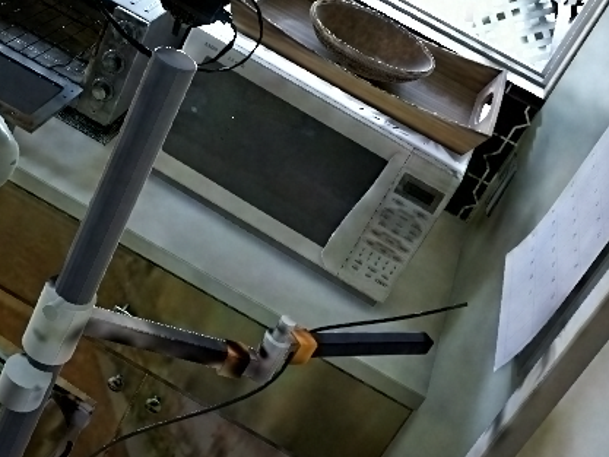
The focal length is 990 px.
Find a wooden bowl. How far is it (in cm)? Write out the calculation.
Position in the image: (355, 47)
Edge pixels: (309, 14), (429, 74)
Size in the image = sqrt((429 - 309)^2 + (74 - 14)^2) = 134 px
Physical size ≈ 23.6 cm
Depth = focal length * physical size / size in the image = 990 * 23.6 / 134 = 174.4 cm
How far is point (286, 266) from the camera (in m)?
1.75
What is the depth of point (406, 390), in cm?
161.5
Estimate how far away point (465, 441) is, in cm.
124.4
